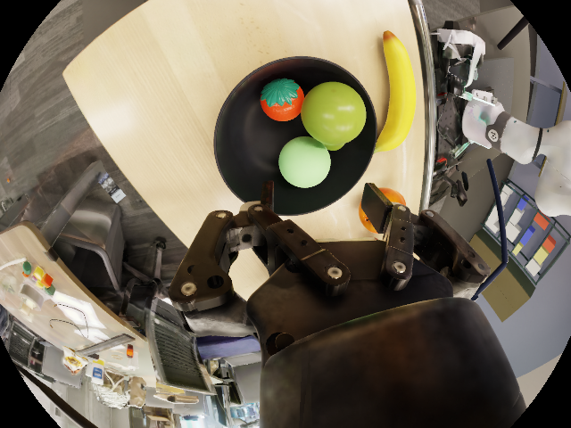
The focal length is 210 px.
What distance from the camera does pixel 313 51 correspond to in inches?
7.63

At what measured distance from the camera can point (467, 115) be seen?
41.2 centimetres

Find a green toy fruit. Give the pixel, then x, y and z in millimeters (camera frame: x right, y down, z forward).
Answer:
(335, 119), at (43, -82, 171)

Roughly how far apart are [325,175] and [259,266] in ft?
0.75

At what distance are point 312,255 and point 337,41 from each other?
253 millimetres

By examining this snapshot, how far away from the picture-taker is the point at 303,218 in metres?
0.34

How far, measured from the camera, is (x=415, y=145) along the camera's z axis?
1.034 feet

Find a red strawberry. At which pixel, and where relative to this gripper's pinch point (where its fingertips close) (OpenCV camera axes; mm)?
(288, 98), offset (-22, -89, 15)

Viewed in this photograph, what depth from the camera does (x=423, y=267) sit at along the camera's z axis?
7.6 centimetres

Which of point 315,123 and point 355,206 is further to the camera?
point 355,206

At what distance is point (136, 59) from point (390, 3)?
319 millimetres

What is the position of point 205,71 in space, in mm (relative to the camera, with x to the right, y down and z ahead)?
(-84, -151, 180)

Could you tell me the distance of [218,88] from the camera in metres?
0.20

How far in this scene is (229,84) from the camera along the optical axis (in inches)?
7.75

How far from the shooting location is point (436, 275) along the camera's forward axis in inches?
2.82

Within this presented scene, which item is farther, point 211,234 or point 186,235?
point 186,235

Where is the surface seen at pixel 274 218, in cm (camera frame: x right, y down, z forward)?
(-0.5, 0.2, 10.4)

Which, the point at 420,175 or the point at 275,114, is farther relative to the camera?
the point at 420,175

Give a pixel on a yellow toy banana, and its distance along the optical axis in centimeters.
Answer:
(390, 132), 25.8 centimeters

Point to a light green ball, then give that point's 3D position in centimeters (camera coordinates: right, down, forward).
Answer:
(299, 169), at (1.4, -4.6, 22.0)

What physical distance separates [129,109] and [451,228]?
1.007ft
